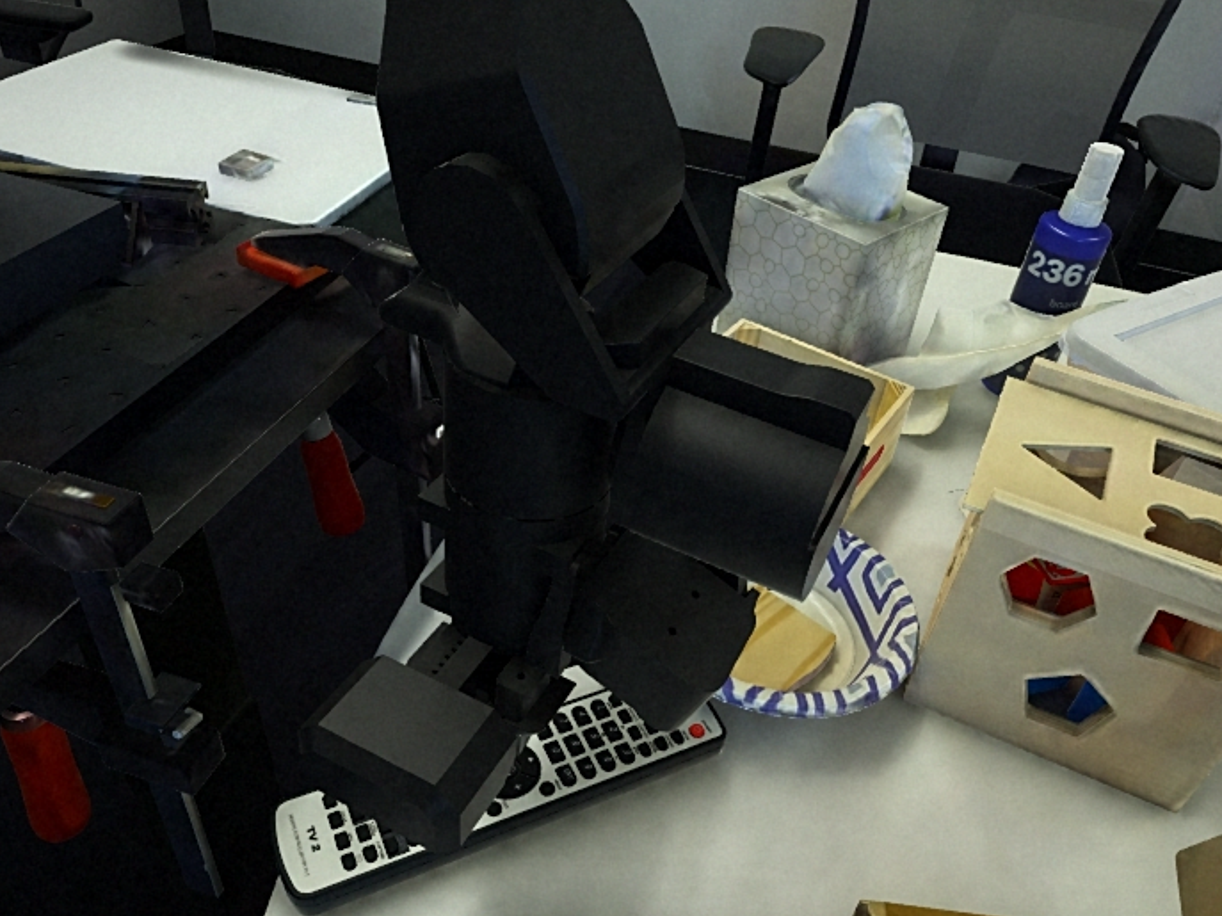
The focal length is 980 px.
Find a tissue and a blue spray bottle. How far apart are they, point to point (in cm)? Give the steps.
Tissue: at (881, 139), depth ≈ 64.1 cm
Blue spray bottle: at (1075, 257), depth ≈ 68.5 cm
Gap across the image ≈ 16.0 cm
Depth gap = 68.5 - 64.1 = 4.4 cm
Straight-line distance = √(gap across the image² + depth gap²) = √(16.0² + 4.4²) = 16.6 cm
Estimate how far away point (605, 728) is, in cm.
46.1
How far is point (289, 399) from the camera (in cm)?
43.0
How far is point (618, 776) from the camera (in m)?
0.44
